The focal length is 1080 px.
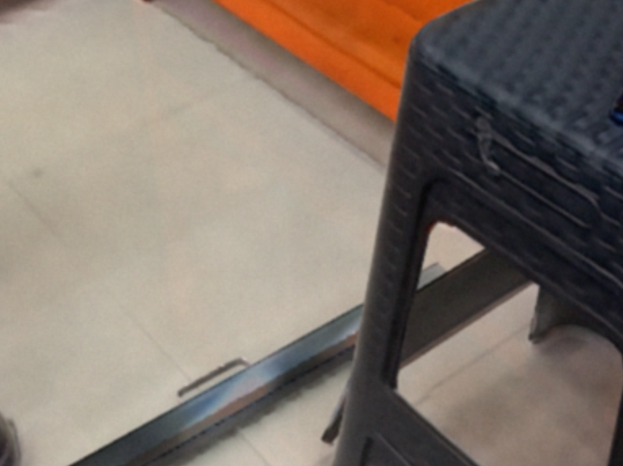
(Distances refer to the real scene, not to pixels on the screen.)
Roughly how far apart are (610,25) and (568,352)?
1.748 ft

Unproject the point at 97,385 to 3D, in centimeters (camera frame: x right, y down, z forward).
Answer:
(-22.6, 16.0, 113.9)

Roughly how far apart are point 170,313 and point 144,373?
0.091 meters

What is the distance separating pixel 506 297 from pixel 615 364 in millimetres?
172

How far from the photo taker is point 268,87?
1556 millimetres

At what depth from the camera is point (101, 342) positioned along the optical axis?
1.185m

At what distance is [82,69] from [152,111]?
0.165 meters

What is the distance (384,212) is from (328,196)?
586 millimetres

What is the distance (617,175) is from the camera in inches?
23.29

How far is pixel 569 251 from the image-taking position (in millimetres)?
641

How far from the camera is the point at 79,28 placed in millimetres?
1694

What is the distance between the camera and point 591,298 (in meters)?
0.642

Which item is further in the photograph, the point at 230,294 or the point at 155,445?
the point at 230,294

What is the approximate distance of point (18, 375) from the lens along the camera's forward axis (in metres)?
1.152

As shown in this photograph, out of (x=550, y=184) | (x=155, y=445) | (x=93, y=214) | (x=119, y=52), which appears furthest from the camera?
(x=119, y=52)

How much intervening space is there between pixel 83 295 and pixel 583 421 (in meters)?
0.566

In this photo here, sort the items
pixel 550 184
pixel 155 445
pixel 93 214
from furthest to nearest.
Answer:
pixel 93 214 > pixel 155 445 > pixel 550 184

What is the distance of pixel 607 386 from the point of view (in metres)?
1.122

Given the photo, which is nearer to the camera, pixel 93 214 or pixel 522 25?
pixel 522 25

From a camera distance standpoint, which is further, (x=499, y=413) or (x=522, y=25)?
(x=499, y=413)

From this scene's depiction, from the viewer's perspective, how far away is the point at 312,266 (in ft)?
4.163

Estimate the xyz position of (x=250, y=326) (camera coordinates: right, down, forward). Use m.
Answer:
(-0.068, 0.104, 1.198)

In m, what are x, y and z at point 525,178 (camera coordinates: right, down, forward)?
(0.129, -0.033, 0.648)
